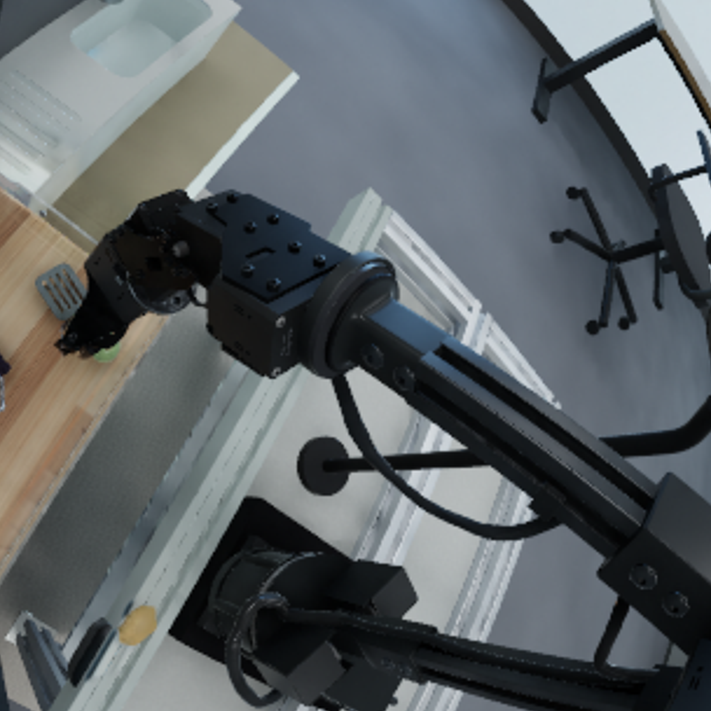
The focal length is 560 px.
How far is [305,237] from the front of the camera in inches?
8.25

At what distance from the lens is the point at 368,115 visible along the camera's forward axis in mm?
1459

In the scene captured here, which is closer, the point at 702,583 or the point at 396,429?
the point at 702,583

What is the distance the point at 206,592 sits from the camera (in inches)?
16.11

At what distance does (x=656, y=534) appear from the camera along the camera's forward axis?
0.447 ft

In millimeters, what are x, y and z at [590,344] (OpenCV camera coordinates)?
(905, -54, 2024)

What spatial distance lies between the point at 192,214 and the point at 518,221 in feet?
5.87

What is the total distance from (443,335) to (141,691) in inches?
16.27

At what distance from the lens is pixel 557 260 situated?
1975mm

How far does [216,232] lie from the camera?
207 millimetres

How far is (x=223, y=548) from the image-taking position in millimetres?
441

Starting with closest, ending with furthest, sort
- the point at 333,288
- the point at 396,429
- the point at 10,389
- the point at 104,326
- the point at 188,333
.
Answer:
1. the point at 333,288
2. the point at 104,326
3. the point at 10,389
4. the point at 396,429
5. the point at 188,333

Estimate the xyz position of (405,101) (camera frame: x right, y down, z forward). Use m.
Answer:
(0.186, -0.765, 1.591)

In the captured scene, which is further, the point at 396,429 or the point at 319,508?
the point at 396,429

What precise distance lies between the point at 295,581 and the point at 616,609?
240 mm

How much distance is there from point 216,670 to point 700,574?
0.45 m

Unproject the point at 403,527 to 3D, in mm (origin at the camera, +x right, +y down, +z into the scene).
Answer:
(55, 179, 574)

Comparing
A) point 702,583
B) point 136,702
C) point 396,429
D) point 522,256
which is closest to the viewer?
point 702,583

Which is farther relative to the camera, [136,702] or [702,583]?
[136,702]

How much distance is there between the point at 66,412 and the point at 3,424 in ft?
0.16

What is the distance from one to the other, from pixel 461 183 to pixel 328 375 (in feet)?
5.23

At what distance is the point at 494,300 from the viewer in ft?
5.37

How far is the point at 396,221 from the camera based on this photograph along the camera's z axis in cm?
64.4
